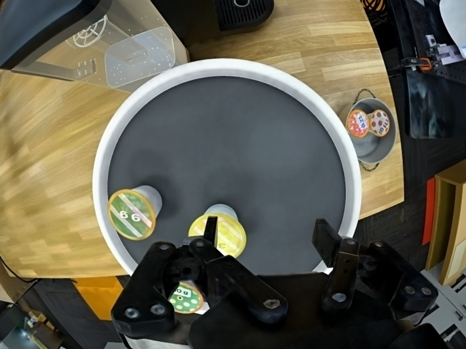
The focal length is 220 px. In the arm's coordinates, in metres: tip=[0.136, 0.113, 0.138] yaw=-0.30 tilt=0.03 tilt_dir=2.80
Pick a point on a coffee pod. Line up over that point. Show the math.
Coffee pod: pixel (143, 212)
Going straight down, the gripper lands at: (259, 201)
Offset right in the image ≈ -0.105 m
Offset up in the image ≈ -0.001 m
Image right, in the arm's axes = (cos(yaw), sin(yaw)) = (cos(-0.30), sin(-0.30)) = (0.955, -0.296)
Image up, in the arm's axes = (-sin(yaw), cos(yaw)) = (0.296, 0.955)
Move = offset right × image right + offset up × image up = -0.105 × (0.955, -0.296) + (-0.001) × (0.296, 0.955) = (-0.101, 0.030) m
Goal = tip + move = (0.136, 0.113) + (-0.101, 0.030) = (0.035, 0.143) m
Length of the move = √((-0.101)² + 0.030²) = 0.105 m
Lined up before moving (within 0.02 m)? 0.105 ≥ 0.02, so no
